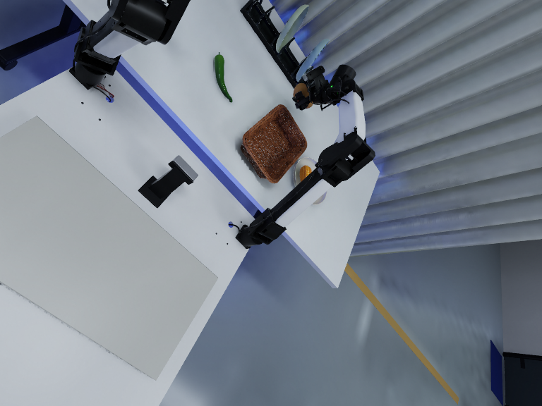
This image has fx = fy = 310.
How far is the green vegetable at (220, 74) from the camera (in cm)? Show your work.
Physical span: about 13.7 cm
Opposite edges: (217, 55), (225, 97)
Apparent span = sqrt((225 - 217)^2 + (97 - 55)^2) = 43 px
Distance = focal length * physical span / apparent span = 310 * 13.7 / 43 = 98.8 cm
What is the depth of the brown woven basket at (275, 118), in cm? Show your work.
Physical span: about 19.4 cm
Opposite edges: (256, 123), (292, 164)
Apparent span = sqrt((292 - 256)^2 + (164 - 123)^2) = 55 px
Distance = focal length * physical span / apparent span = 310 * 19.4 / 55 = 109.3 cm
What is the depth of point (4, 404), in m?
0.54
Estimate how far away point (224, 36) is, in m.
1.09
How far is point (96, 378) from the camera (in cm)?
63.8
